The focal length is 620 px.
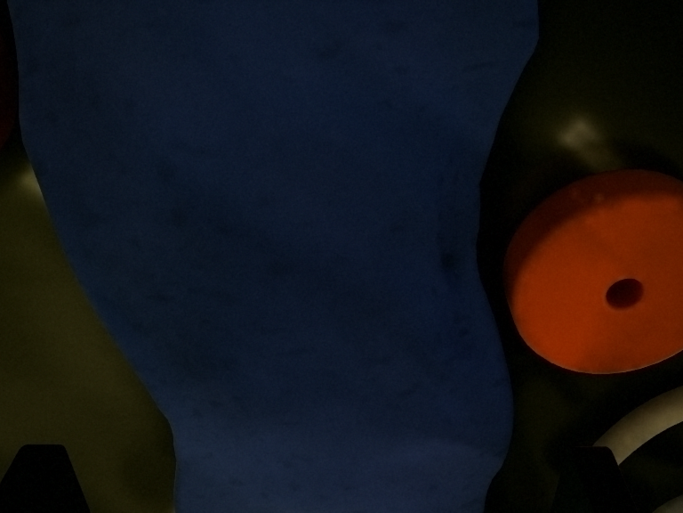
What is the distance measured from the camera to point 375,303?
8.9 centimetres

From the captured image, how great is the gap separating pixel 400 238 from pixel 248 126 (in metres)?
0.025

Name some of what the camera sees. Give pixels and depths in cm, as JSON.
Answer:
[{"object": "orange disc", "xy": [655, 241], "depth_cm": 9.6}]

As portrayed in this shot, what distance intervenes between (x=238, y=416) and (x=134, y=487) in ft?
0.206

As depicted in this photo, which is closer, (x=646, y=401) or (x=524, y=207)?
(x=524, y=207)

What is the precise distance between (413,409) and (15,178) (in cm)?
7.7

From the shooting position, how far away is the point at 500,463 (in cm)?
11.8

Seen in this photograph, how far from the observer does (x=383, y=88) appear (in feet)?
0.254

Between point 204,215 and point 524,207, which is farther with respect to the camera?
point 524,207

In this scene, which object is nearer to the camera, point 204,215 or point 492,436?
point 204,215

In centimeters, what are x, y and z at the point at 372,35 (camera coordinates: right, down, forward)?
(0.4, -2.6, 7.4)

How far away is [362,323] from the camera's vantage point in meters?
0.091

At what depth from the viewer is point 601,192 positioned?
9.5cm

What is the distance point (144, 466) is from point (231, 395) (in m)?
0.059

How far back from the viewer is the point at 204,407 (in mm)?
105

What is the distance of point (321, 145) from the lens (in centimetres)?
7.8

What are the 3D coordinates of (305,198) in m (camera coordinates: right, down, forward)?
(-0.005, -0.008, 0.081)

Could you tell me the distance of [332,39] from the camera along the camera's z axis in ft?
0.243
